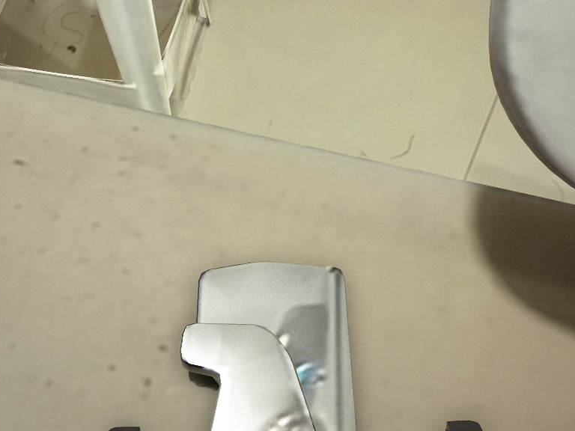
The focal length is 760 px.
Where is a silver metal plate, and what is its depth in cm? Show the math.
Pixel: (266, 356)
Edges: (180, 346), (350, 346)
Size in pixels = 350 - 180 = 170 px
Actual size ≈ 4.5 cm
Depth = focal length × actual size / size in pixels = 760 × 4.5 / 170 = 20.1 cm
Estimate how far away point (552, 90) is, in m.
0.15
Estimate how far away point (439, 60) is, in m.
1.37
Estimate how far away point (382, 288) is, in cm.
21.4
